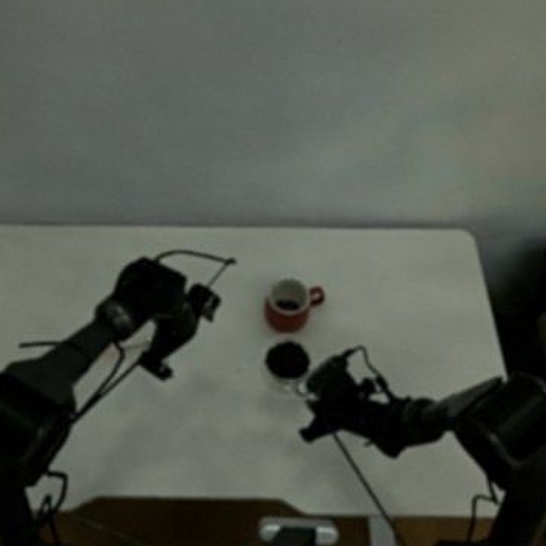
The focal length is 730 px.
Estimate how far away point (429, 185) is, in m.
1.503
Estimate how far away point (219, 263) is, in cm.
155.3
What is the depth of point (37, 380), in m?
0.764
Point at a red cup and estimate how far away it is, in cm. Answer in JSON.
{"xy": [294, 286], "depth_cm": 145.2}
